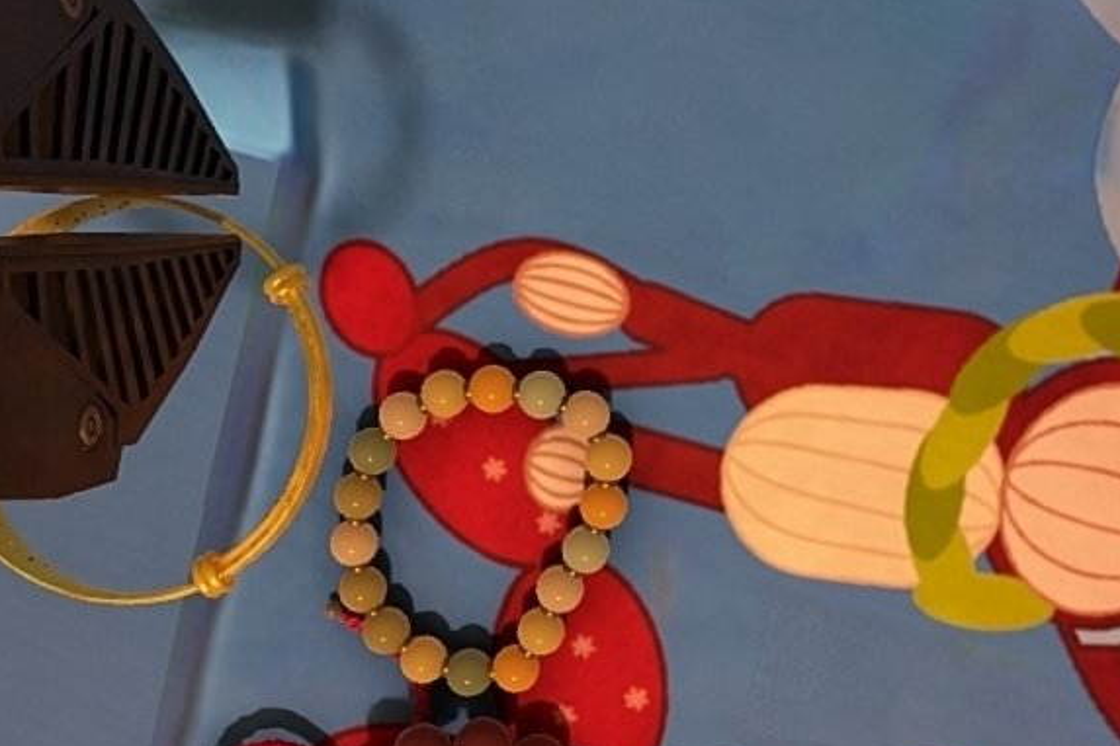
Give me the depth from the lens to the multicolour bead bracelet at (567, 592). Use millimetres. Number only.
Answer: 253
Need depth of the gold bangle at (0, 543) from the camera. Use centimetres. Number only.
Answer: 19.6
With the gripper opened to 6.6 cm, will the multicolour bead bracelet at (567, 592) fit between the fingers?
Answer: Yep
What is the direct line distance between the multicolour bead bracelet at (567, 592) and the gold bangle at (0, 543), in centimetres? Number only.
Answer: 9.9
